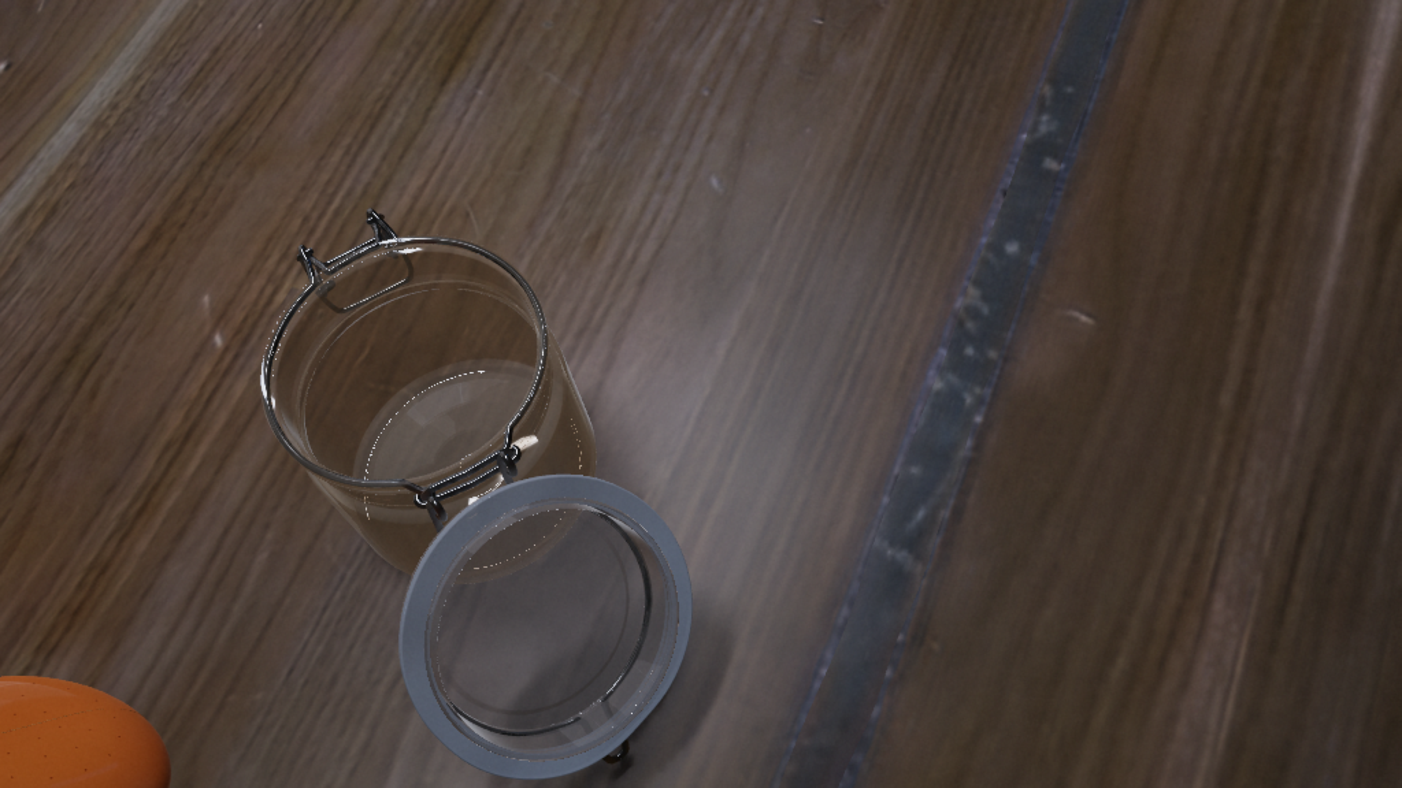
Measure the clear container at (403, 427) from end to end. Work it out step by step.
Physical size ~ 16.0 cm
Edge pixels: (352, 249), (616, 761)
Apparent size = sqrt((616 - 352)**2 + (761 - 249)**2) = 576 px
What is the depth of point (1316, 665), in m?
0.364
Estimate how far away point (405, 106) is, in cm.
49.8
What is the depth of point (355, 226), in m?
0.473
